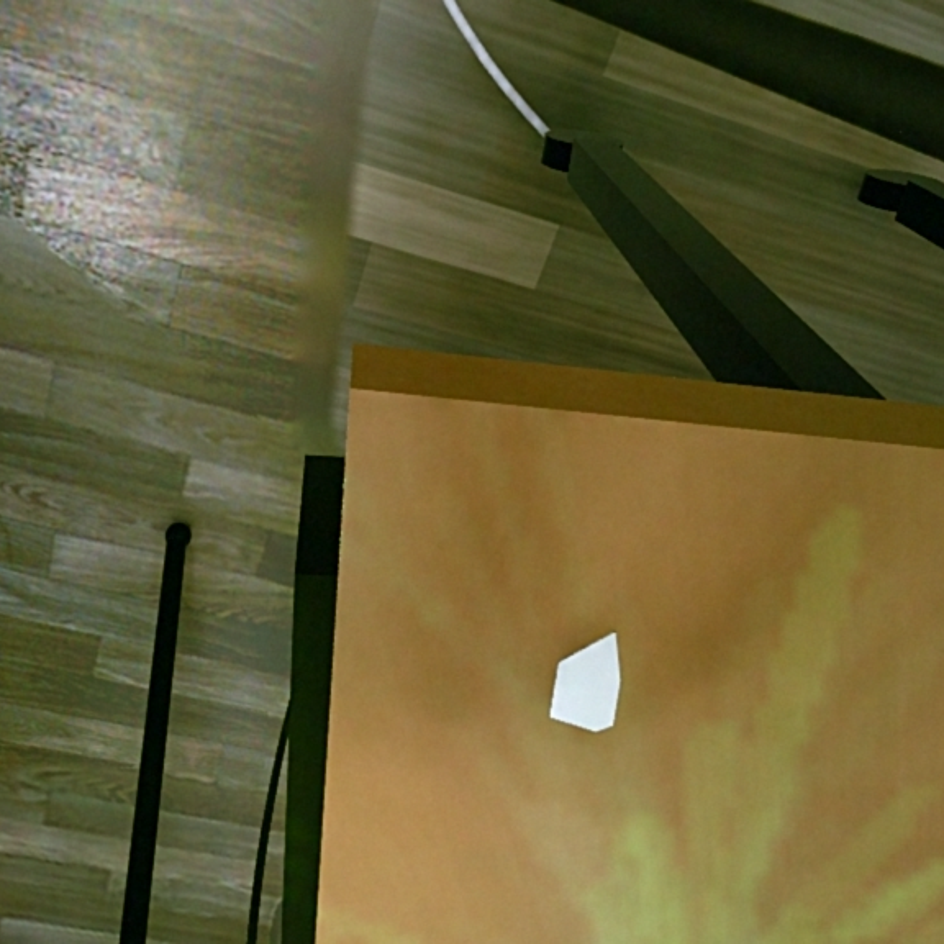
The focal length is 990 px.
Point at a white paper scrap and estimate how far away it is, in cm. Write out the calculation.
Pixel: (595, 677)
Edge pixels: (557, 673), (619, 683)
Span in the image = √((619 - 557)² + (683 - 673)²) = 63 px
True span ≈ 1.2 cm
Distance = focal length × true span / span in the image = 990 × 1.2 / 63 = 18.9 cm
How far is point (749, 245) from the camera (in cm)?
95.4
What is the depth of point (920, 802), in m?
0.21
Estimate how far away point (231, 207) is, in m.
0.91
